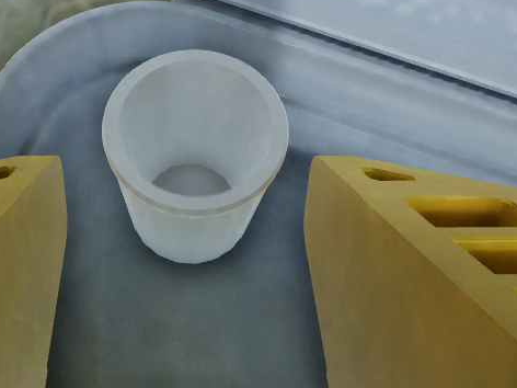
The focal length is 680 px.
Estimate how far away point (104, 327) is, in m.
0.107
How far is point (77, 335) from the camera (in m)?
0.107
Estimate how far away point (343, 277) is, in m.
0.080
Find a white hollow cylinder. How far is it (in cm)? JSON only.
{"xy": [176, 174], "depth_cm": 11.7}
